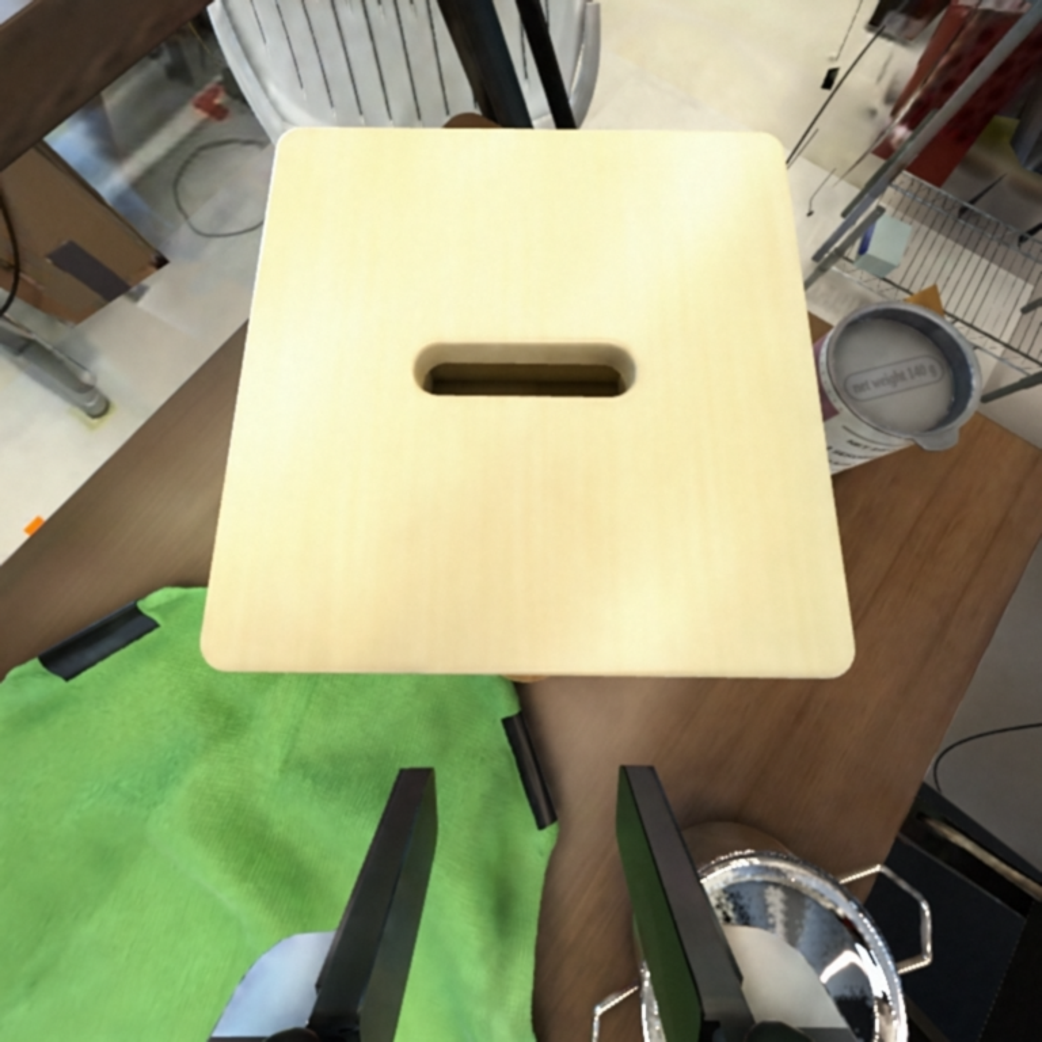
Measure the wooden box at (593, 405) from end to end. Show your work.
True span ≈ 14.6 cm
Endpoints: (237, 402), (820, 408)
Span in pixels = √((820 - 237)² + (408 - 402)²) = 583 px
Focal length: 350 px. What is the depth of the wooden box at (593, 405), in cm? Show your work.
Distance = focal length · true span / span in pixels = 350 · 14.6 / 583 = 8.8 cm
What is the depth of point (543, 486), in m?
0.084
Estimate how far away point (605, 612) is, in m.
0.079
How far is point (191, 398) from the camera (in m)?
0.206
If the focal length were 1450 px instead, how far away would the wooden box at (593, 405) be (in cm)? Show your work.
Distance = focal length · true span / span in pixels = 1450 · 14.6 / 583 = 36.3 cm
